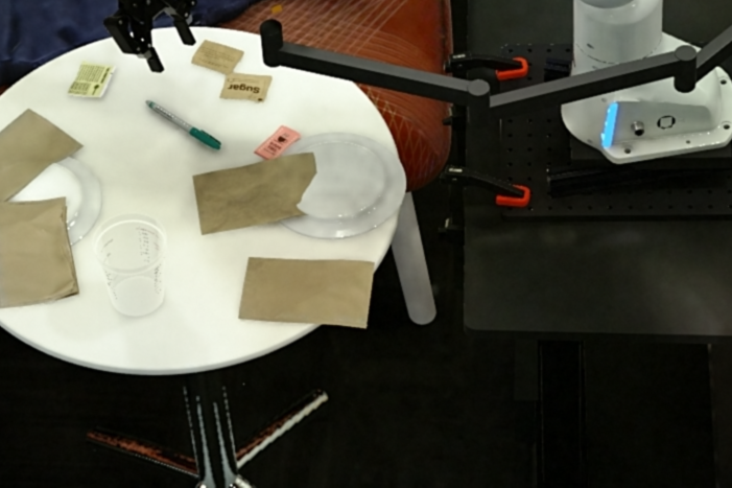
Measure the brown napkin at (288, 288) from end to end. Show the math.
True size ≈ 16.4 cm
Endpoints: (243, 286), (370, 294)
Size in pixels = √((370 − 243)² + (294 − 286)²) = 127 px
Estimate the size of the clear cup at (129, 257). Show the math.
True size ≈ 13.4 cm
Endpoints: (129, 212), (129, 316)
Size in pixels = 316 − 212 = 104 px
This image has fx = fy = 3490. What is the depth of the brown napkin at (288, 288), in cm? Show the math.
Distance from the camera = focal length × true size ÷ size in pixels = 3490 × 16.4 ÷ 127 = 450.7 cm
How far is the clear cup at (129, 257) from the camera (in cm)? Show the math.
Distance from the camera = focal length × true size ÷ size in pixels = 3490 × 13.4 ÷ 104 = 449.7 cm
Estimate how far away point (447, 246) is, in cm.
545.6
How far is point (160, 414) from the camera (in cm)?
526.3
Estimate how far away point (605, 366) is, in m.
5.12
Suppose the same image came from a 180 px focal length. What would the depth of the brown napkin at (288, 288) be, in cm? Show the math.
Distance from the camera = focal length × true size ÷ size in pixels = 180 × 16.4 ÷ 127 = 23.2 cm
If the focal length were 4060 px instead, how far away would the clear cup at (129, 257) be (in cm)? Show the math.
Distance from the camera = focal length × true size ÷ size in pixels = 4060 × 13.4 ÷ 104 = 523.1 cm
